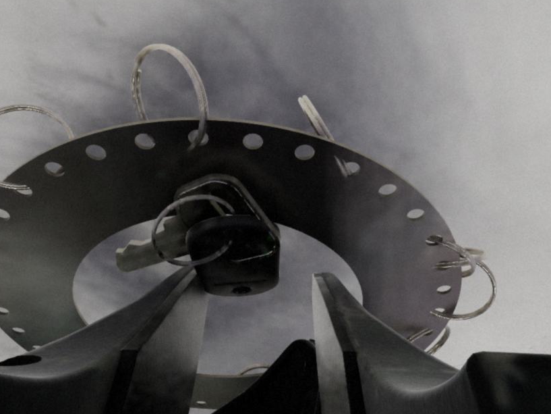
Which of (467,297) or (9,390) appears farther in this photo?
(467,297)

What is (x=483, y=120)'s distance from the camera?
18.6 cm

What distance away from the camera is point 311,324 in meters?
0.25

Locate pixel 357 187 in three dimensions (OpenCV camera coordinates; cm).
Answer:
(1.9, -0.4, 11.8)

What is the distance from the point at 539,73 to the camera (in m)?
0.18

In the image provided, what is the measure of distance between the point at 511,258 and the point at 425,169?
0.07m

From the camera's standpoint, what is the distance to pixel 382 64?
0.17 meters

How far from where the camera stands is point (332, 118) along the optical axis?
0.581 ft

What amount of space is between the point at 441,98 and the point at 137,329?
0.431 feet

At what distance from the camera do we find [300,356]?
16.8 centimetres

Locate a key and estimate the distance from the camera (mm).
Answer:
(224,262), 131 mm

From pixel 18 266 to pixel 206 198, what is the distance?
0.211 feet

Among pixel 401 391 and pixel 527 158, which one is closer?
pixel 401 391

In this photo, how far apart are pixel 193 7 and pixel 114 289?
12.1 centimetres

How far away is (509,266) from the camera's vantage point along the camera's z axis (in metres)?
0.24

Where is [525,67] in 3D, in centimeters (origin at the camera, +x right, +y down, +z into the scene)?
(8.4, -4.6, 17.5)

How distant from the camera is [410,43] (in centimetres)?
16.4

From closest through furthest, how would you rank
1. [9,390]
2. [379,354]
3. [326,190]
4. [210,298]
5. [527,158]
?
[9,390] → [379,354] → [326,190] → [527,158] → [210,298]

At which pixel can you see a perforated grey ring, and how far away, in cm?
(107, 187), 11.7 cm
